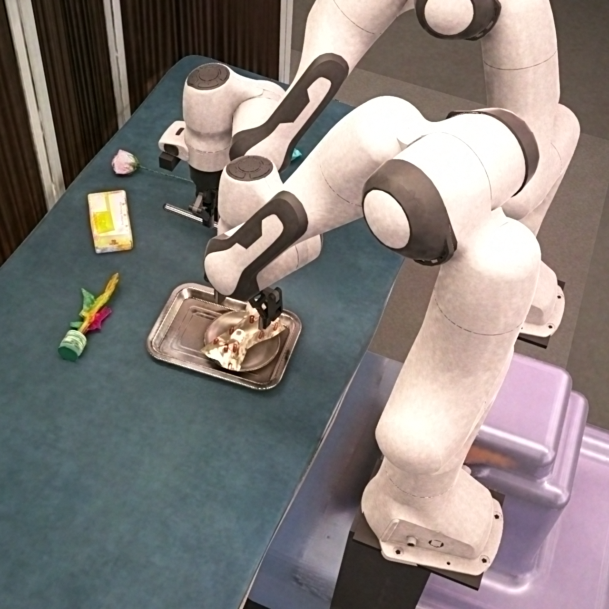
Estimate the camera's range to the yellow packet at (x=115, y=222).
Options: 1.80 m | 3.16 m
1.80 m
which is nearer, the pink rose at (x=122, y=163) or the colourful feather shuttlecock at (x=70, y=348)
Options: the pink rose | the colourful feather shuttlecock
the colourful feather shuttlecock
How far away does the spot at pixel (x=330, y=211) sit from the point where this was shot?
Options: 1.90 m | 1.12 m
1.12 m
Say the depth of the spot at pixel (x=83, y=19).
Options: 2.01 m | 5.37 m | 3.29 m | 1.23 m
2.01 m
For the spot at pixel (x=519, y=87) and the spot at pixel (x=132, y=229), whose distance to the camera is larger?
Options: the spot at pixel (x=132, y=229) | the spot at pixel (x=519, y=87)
the spot at pixel (x=132, y=229)
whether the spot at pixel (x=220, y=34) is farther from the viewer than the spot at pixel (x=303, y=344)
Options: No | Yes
Yes
